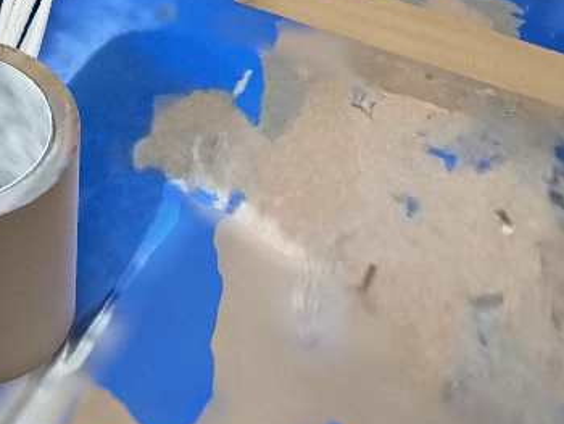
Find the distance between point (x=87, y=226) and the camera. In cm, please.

Approx. 43.3 cm.

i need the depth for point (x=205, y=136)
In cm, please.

Approx. 49.8 cm.

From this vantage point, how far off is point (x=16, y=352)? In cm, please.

Approx. 34.5 cm.

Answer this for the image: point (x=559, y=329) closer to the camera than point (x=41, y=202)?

No.

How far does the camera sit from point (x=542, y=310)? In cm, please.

Approx. 48.0 cm.

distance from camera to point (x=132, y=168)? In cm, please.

Approx. 46.7 cm.

